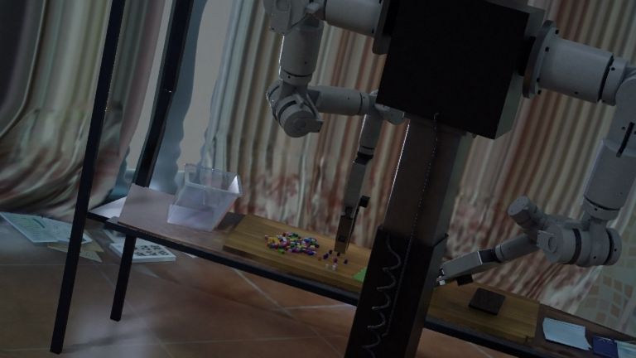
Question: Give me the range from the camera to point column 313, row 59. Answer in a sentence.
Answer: Point column 313, row 59 has a depth from the camera of 2.81 m.

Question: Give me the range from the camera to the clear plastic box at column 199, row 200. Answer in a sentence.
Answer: The clear plastic box at column 199, row 200 has a depth from the camera of 3.23 m.

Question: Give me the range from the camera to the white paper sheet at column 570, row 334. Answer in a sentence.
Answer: The white paper sheet at column 570, row 334 has a depth from the camera of 3.13 m.

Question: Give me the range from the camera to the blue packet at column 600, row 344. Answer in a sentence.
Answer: The blue packet at column 600, row 344 has a depth from the camera of 3.12 m.

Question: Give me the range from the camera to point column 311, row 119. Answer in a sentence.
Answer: Point column 311, row 119 has a depth from the camera of 2.87 m.

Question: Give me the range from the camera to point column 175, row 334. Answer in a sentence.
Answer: Point column 175, row 334 has a depth from the camera of 3.67 m.

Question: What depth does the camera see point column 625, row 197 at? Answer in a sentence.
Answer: The estimated depth of point column 625, row 197 from the camera is 2.42 m.

